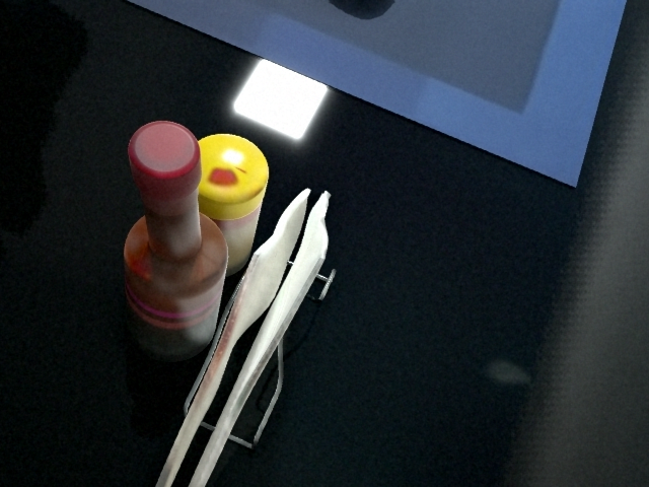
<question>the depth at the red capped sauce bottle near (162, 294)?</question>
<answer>15.7 inches</answer>
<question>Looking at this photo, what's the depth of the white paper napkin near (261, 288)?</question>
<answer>17.7 inches</answer>
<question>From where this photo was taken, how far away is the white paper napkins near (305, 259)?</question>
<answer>17.3 inches</answer>
